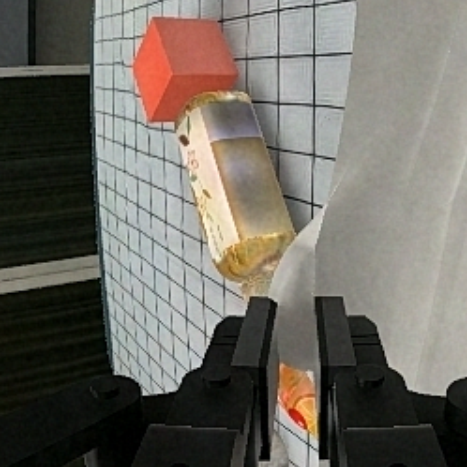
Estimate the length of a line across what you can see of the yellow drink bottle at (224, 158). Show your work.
Real size ≈ 15.6 cm
Opposite edges: (202, 93), (264, 277)
Size in pixels = √((264 − 202)² + (277 − 93)²) = 194 px
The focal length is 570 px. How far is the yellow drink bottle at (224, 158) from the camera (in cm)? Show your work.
Depth = focal length × real size / size in pixels = 570 × 15.6 / 194 = 45.8 cm
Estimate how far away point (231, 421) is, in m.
0.080
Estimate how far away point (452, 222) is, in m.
0.192
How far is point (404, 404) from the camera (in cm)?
8.4
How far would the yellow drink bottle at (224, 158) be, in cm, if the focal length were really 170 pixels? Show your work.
Depth = focal length × real size / size in pixels = 170 × 15.6 / 194 = 13.7 cm
